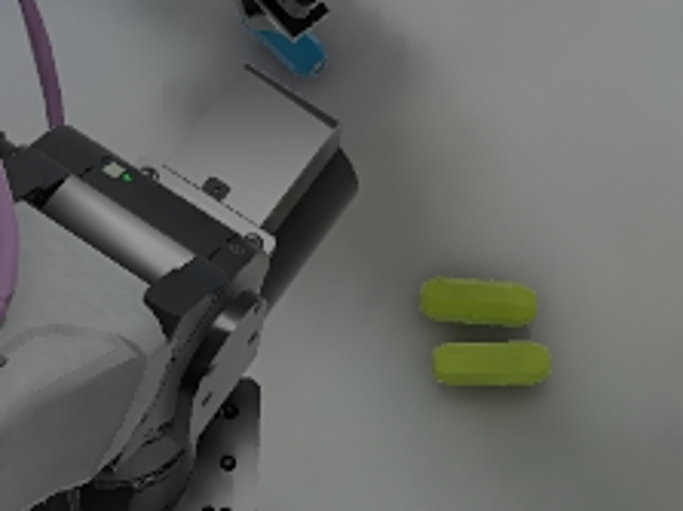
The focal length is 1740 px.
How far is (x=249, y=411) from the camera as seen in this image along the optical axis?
2.045 feet

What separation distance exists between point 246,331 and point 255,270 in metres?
0.017

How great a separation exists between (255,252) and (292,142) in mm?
81

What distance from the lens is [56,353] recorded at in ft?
1.279

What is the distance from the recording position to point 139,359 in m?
0.410

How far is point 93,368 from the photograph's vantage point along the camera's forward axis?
1.301 ft

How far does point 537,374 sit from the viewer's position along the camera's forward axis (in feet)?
2.571

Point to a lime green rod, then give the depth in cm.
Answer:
(457,295), 79.2 cm

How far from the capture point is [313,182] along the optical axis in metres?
0.550

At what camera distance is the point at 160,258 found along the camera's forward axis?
0.443 m

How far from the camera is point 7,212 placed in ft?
1.348

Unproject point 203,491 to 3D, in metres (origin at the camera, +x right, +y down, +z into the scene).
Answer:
(-0.048, 0.082, 0.609)

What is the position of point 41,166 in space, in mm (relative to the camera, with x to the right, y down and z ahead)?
(-78, -23, 447)
